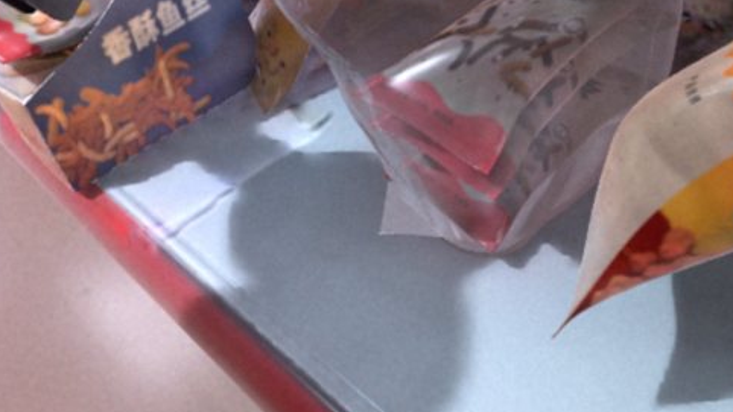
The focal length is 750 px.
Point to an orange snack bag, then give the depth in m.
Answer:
(686, 204), 0.259 m

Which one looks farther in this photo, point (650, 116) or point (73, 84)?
point (73, 84)

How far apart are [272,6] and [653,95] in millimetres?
343

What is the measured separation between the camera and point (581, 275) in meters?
0.287

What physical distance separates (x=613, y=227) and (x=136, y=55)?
35.4 centimetres

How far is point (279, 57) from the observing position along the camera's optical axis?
0.544 meters

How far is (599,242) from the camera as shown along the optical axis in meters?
0.279

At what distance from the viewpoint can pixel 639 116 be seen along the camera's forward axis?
26.6 cm

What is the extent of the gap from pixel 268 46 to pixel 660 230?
13.97 inches

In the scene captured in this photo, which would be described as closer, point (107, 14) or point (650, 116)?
point (650, 116)

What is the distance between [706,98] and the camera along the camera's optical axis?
23.8 centimetres

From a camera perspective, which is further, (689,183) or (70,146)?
(70,146)

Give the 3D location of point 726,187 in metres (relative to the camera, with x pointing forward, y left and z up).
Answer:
(0.250, -0.119, 0.006)

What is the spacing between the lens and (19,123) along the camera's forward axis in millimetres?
509

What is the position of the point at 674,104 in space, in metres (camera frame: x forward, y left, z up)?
(0.250, -0.102, 0.034)

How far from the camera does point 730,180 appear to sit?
24.8 cm

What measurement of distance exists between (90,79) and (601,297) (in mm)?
358

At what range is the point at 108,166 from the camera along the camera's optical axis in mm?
527
